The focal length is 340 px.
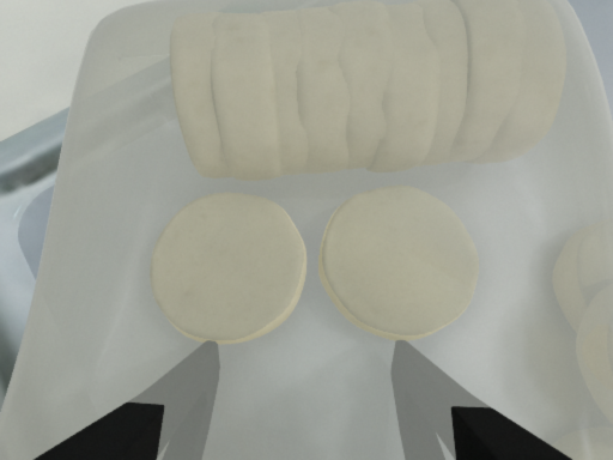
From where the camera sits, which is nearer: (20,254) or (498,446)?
(498,446)

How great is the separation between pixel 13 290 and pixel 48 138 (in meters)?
0.061

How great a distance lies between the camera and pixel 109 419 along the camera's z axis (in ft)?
0.212

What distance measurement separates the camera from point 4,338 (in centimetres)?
11.1

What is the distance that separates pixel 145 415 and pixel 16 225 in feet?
0.374

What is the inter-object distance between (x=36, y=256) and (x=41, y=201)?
0.024 metres

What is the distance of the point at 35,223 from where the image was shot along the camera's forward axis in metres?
0.135

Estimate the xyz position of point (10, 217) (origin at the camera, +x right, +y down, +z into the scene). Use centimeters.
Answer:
(-11.7, -0.5, 13.5)

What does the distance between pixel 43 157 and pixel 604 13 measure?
0.883 ft

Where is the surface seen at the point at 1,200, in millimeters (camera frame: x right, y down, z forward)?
(-120, -12, 134)

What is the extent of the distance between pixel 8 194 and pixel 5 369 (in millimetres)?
69

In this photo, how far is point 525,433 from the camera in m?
0.061

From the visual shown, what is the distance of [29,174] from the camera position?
0.138 meters

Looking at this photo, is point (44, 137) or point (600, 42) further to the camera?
point (600, 42)

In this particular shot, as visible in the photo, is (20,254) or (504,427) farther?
(20,254)

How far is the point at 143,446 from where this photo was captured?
0.203 feet

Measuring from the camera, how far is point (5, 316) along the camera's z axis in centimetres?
11.5

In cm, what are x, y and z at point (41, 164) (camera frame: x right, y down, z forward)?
(-10.8, -2.7, 13.9)

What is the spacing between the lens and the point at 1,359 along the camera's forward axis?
108 mm

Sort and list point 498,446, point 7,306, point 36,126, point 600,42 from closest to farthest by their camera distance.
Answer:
point 498,446
point 7,306
point 36,126
point 600,42

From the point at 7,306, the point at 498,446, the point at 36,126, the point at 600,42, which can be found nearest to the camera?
the point at 498,446

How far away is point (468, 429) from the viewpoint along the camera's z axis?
62 millimetres
